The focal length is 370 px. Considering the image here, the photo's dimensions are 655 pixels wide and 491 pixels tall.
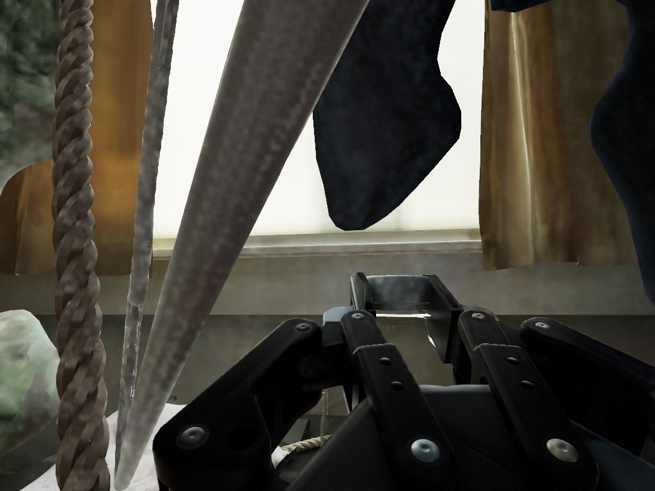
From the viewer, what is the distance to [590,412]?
0.106 metres

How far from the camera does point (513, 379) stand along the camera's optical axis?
88 millimetres

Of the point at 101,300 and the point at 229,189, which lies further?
the point at 101,300

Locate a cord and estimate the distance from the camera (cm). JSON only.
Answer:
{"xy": [91, 463], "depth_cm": 9.5}

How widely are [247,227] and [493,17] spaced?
43.89 inches

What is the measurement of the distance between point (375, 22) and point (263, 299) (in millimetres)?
840

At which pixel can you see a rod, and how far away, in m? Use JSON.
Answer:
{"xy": [245, 146], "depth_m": 0.027}

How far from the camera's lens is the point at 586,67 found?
34.95 inches

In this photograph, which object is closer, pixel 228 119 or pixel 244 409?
pixel 228 119

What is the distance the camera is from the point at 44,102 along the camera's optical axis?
17.8 cm

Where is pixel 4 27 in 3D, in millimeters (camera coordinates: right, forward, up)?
(-153, 178, 104)

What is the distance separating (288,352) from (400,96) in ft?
0.702

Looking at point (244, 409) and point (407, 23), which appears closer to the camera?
point (244, 409)

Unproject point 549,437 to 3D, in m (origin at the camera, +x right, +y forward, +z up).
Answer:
(0.043, 0.072, -0.037)

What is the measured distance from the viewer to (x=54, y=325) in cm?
113.8

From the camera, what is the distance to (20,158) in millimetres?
177

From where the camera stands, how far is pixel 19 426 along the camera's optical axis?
163mm

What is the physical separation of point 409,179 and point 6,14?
0.237 meters

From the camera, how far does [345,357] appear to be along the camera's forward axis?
0.120 metres
